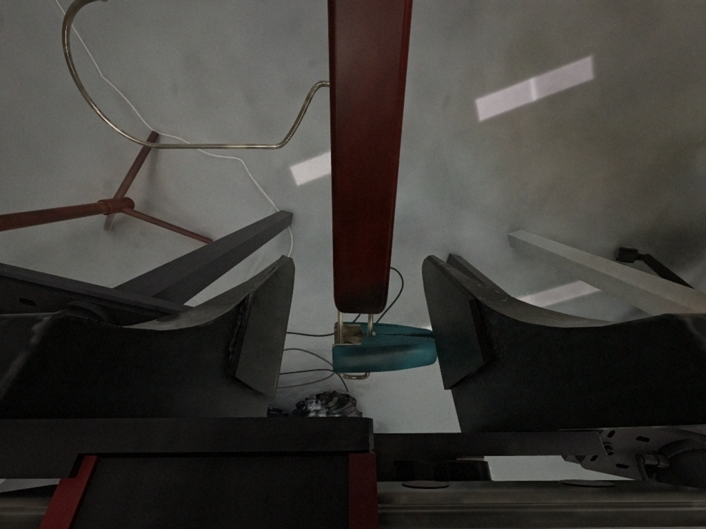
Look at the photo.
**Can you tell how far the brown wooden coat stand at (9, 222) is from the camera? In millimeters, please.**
557 millimeters.

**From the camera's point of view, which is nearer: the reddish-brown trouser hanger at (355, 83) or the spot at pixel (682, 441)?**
The reddish-brown trouser hanger at (355, 83).

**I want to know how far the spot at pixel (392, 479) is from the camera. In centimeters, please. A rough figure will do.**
7 centimeters.

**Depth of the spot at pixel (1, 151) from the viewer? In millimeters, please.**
936 millimeters.

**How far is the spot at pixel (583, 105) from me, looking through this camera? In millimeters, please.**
857 millimeters.

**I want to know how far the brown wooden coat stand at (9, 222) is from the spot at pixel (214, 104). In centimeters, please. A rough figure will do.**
59 centimeters.

